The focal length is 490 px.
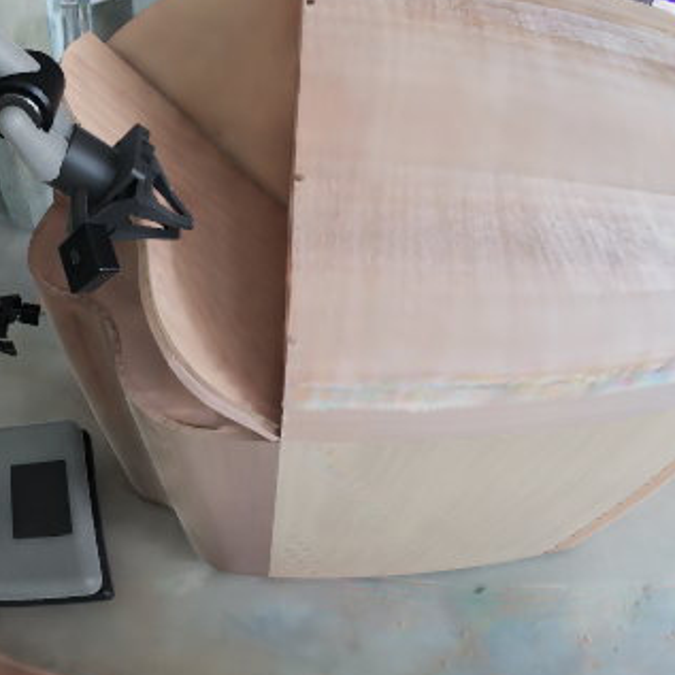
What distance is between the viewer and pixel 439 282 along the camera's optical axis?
1.431 feet

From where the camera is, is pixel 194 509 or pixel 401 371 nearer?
pixel 401 371

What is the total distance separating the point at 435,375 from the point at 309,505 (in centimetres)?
34.6

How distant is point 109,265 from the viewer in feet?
1.030

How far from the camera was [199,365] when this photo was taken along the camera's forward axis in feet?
1.483

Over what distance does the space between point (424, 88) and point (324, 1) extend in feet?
0.420

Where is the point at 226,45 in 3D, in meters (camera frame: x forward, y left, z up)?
(0.535, 0.140, 0.371)

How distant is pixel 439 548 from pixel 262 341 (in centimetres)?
69.8

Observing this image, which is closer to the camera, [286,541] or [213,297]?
[213,297]

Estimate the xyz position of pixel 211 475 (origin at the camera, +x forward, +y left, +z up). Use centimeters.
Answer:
(60.2, 15.4, -18.3)

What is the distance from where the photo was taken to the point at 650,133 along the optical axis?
45.6 cm

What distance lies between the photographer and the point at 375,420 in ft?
1.629

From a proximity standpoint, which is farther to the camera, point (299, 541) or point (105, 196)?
point (299, 541)

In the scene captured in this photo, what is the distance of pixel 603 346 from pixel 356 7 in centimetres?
42.3

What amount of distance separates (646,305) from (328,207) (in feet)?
1.191

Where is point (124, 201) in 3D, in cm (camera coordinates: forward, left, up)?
(35.3, 17.1, 10.4)

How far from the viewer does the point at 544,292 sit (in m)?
0.450

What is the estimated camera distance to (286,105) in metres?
0.611

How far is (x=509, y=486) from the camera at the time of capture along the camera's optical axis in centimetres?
70.9

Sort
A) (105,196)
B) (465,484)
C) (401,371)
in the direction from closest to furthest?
(105,196)
(401,371)
(465,484)

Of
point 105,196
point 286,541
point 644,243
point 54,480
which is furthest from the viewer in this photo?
point 54,480

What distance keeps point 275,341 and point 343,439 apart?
0.141 m

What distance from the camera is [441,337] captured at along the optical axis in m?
0.439
